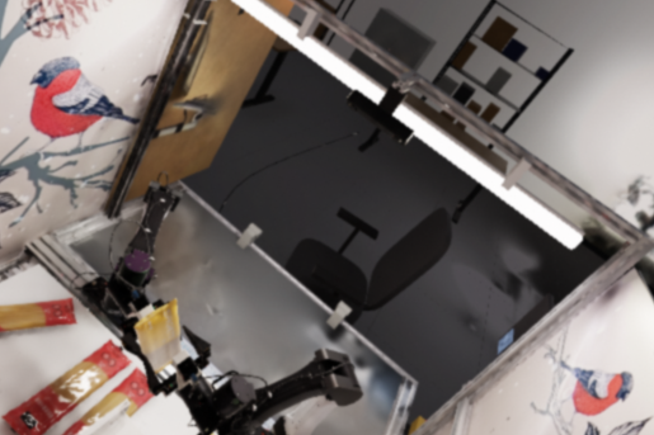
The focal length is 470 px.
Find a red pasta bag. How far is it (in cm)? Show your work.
Pixel: (83, 381)
Edges: (58, 377), (78, 405)
Apparent span = sqrt((78 - 58)^2 + (405 - 377)^2) = 34 px
True span: about 8.2 cm
Distance from the camera = focal length * true span / apparent span = 470 * 8.2 / 34 = 113.4 cm
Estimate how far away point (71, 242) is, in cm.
146.3
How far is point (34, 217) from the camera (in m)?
1.330
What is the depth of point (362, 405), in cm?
155.0
